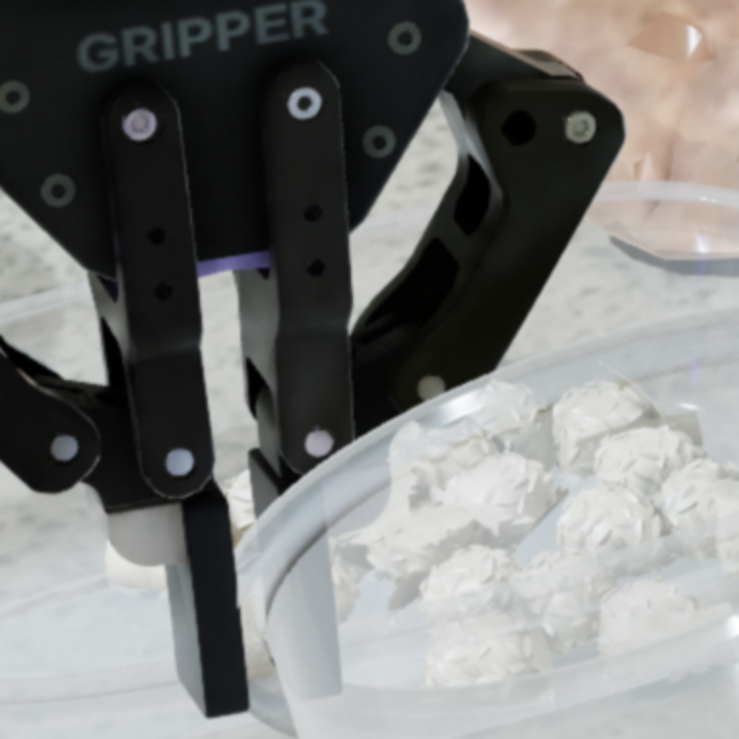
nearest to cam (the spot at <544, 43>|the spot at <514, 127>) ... spot at <514, 127>
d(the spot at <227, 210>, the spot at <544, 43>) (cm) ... 43.4
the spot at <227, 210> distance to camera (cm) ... 81.5
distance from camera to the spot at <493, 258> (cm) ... 82.7
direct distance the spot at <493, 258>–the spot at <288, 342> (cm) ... 3.5
